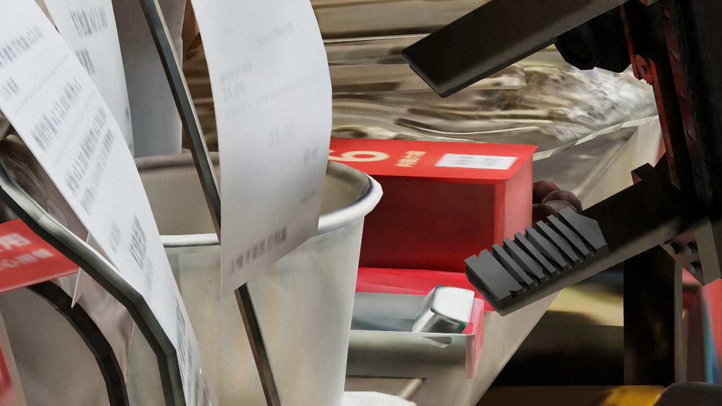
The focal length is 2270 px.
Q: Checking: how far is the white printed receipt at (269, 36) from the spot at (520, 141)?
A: Around 49.2 centimetres.
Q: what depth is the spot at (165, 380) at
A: Around 38.1 centimetres.
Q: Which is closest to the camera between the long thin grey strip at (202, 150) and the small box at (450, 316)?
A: The long thin grey strip.
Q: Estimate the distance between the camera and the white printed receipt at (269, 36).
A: Around 52.4 centimetres.
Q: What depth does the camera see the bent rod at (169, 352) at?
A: Around 37.9 centimetres.
